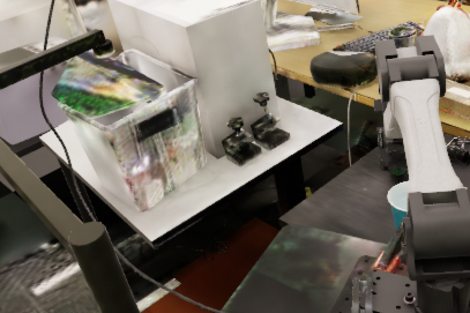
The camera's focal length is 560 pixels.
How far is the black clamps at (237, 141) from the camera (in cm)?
162.4
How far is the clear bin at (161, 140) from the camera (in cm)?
152.2
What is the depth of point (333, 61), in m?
1.689
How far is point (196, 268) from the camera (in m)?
2.222
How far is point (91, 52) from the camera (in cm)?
164.6
